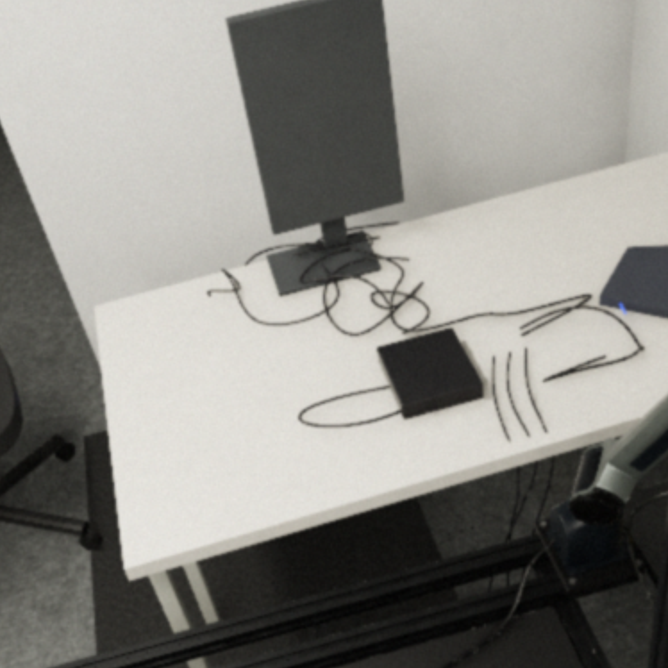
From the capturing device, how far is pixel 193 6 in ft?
7.192

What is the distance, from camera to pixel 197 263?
2.590 m

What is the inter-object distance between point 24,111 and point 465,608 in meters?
1.558

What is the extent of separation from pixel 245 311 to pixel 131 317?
0.787 feet

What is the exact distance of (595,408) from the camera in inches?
61.56

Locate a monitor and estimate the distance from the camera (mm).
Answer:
(297, 125), 1793 mm

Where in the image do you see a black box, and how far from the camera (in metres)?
[415, 386], 1.611 metres

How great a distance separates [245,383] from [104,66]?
3.026 ft

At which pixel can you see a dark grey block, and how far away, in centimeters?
[651, 277], 176.4 centimeters

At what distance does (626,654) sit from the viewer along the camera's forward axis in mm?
2041

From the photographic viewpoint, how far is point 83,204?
2.412 meters

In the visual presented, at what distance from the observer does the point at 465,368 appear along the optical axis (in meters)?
1.627

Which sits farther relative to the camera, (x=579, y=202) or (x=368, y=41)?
(x=579, y=202)

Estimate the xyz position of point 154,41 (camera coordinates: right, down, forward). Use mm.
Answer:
(-405, -657, 2218)

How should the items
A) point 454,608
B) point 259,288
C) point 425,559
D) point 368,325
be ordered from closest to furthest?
1. point 454,608
2. point 368,325
3. point 259,288
4. point 425,559

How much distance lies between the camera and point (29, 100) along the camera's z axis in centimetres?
223.0

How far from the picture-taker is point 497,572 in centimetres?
137.3

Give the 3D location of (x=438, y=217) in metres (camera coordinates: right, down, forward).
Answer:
(0.219, -0.245, 2.053)

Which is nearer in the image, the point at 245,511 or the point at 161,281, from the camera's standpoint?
the point at 245,511

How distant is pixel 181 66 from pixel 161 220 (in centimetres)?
40.5
